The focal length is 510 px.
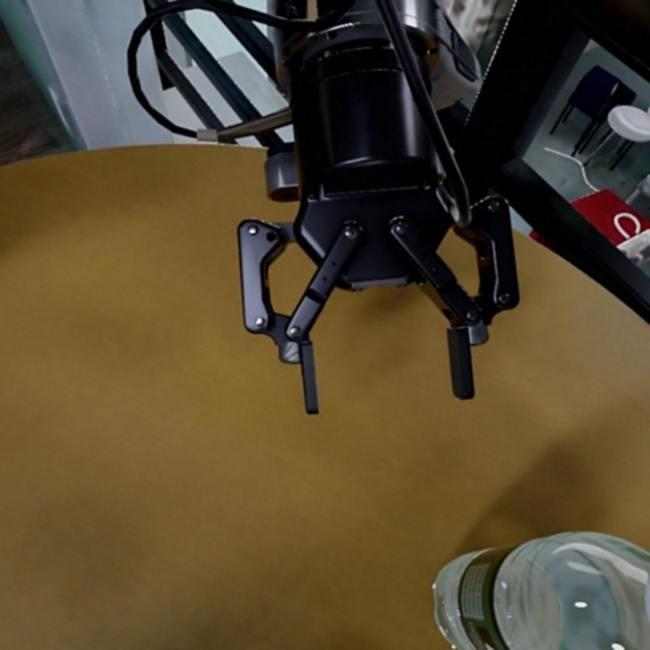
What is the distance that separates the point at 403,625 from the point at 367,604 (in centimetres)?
2.7

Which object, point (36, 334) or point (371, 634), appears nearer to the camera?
point (371, 634)

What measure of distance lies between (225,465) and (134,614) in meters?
0.109

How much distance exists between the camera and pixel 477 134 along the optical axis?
1.795ft

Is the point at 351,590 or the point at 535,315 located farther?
the point at 535,315

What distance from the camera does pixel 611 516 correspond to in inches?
15.30

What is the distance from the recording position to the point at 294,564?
1.166 feet

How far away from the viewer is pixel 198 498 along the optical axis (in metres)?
0.370

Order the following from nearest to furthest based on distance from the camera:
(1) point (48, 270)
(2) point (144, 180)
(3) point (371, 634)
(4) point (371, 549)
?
(3) point (371, 634) < (4) point (371, 549) < (1) point (48, 270) < (2) point (144, 180)

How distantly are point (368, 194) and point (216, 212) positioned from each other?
0.854 ft

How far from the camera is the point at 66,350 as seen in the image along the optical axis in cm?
41.4

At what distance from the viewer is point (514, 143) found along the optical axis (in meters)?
0.517

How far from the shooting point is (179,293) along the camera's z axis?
0.447 m

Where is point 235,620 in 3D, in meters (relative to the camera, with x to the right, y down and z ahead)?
(-0.059, 0.194, 0.337)

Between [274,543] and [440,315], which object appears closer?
[274,543]

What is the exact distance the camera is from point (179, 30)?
3.790ft

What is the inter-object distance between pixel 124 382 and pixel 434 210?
276mm

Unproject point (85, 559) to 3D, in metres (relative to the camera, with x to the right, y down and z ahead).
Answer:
(-0.161, 0.158, 0.346)

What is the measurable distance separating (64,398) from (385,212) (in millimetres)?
289

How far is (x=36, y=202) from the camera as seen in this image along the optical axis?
479mm

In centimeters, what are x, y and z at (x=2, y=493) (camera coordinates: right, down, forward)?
(-22.6, 11.8, 36.1)

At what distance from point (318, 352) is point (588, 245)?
0.289 m

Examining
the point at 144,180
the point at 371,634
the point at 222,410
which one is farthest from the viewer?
the point at 144,180
